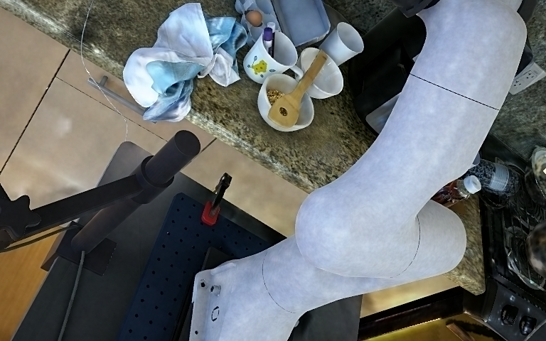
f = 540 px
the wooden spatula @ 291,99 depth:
43.7 inches
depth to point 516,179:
58.4 inches
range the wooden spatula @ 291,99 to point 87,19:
16.5 inches
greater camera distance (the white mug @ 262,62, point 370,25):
point 370,25
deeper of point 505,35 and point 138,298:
point 138,298
